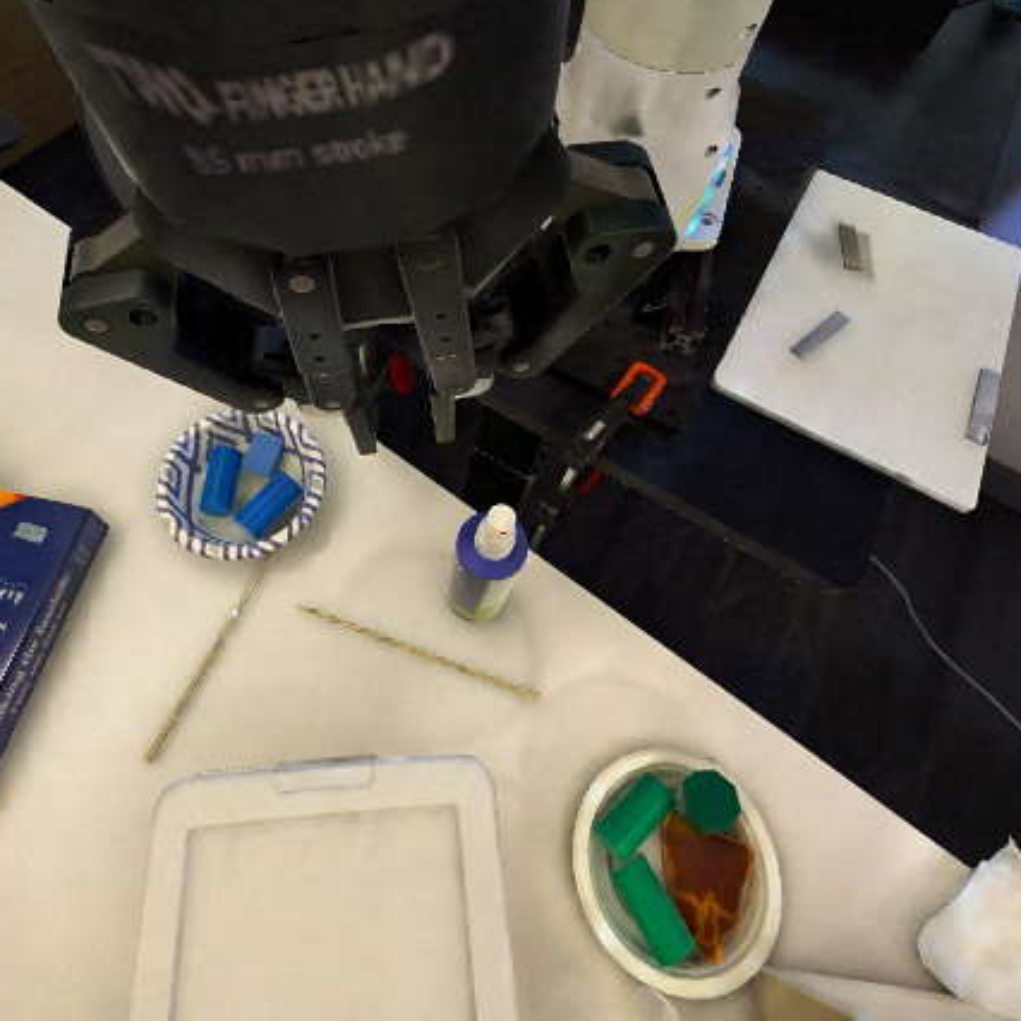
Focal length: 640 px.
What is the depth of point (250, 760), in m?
0.50
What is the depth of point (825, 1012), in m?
0.37
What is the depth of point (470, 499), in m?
0.87
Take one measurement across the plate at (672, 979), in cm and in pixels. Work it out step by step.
Actual size ≈ 15.1 cm
Opposite edges: (582, 905), (771, 842)
Size in the image = sqrt((771 - 582)^2 + (905 - 842)^2) = 199 px
